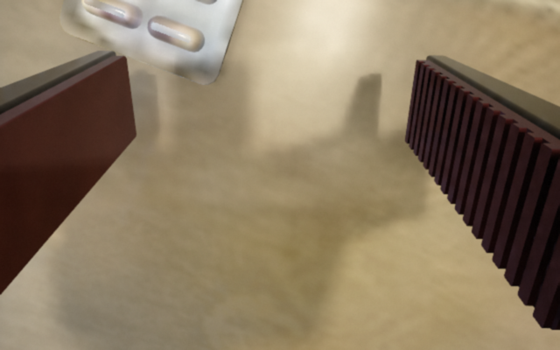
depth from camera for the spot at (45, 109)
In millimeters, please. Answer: That's 71 mm.
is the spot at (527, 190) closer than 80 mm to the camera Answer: Yes.
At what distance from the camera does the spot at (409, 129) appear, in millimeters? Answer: Roughly 114 mm from the viewpoint.
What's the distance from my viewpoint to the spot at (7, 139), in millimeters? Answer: Depth: 61 mm.
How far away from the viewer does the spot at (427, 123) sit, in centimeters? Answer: It's 10.0 cm away.
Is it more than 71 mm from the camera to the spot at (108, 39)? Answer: Yes.
